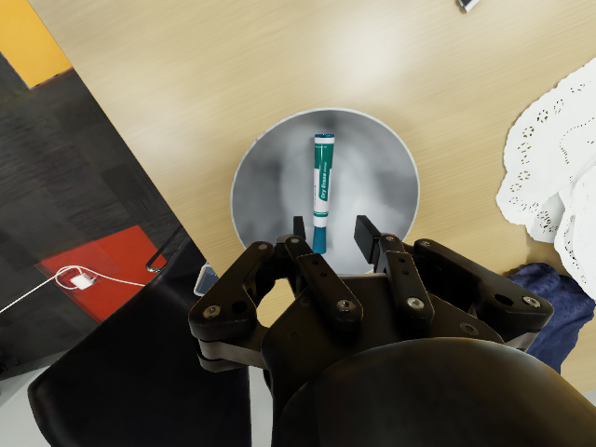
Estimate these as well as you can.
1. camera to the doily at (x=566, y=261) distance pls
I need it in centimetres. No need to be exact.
27
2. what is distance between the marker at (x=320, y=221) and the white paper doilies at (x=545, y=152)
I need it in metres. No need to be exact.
0.27
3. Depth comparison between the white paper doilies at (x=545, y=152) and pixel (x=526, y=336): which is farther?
white paper doilies at (x=545, y=152)
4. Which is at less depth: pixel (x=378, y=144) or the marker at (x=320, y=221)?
pixel (x=378, y=144)
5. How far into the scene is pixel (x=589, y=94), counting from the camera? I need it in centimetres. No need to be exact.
22
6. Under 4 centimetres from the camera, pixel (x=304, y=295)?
No.
